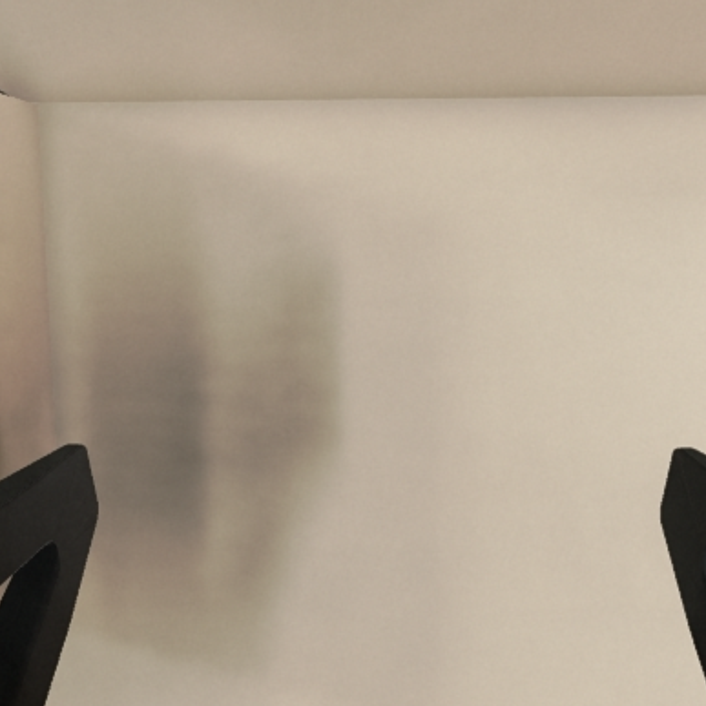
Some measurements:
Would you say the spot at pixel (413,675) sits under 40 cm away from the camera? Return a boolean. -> True
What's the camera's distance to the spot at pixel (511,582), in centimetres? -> 19.8 cm.
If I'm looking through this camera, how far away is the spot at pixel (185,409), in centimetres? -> 18.9 cm.
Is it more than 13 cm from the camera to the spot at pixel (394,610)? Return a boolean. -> True
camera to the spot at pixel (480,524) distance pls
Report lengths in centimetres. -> 19.5 cm.
